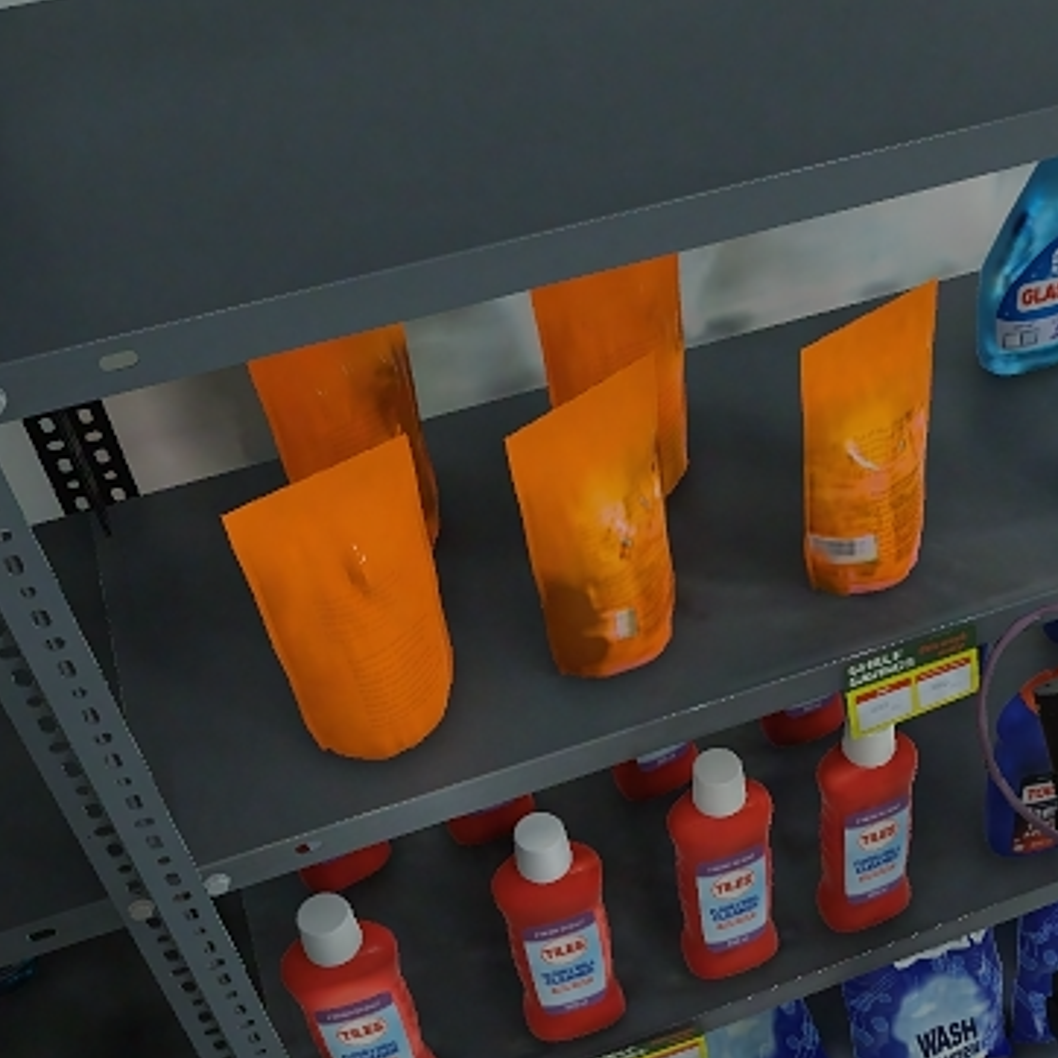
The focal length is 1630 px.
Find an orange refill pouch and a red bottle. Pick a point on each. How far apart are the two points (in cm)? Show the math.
Orange refill pouch: pixel (878, 474), depth ≈ 109.5 cm
Red bottle: pixel (550, 913), depth ≈ 122.7 cm
Gap across the image ≈ 39.5 cm
Depth gap = 122.7 − 109.5 = 13.2 cm
Total distance = √(gap across the image² + depth gap²) = √(39.5² + 13.2²) = 41.6 cm
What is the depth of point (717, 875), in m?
1.29
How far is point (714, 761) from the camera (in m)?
1.23
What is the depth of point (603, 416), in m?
1.01
